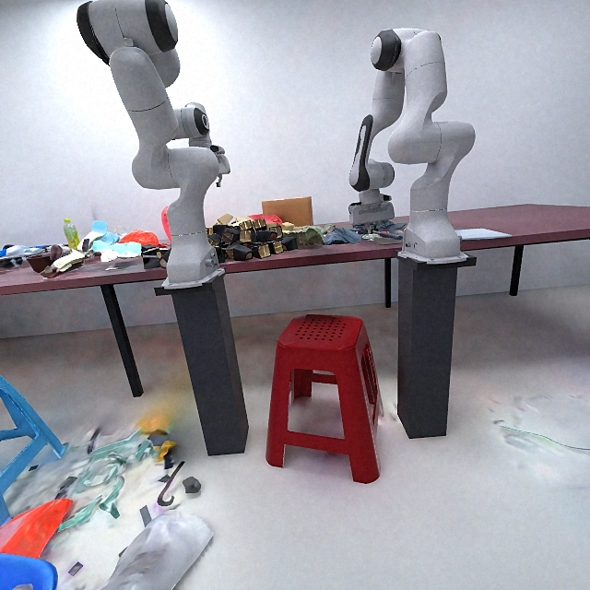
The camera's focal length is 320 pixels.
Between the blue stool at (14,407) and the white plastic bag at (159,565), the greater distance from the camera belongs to the blue stool.
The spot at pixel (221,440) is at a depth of 1189mm.
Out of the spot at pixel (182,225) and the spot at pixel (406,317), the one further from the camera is the spot at pixel (406,317).
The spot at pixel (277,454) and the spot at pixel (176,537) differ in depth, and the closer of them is the spot at pixel (176,537).
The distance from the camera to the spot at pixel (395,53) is 934mm.
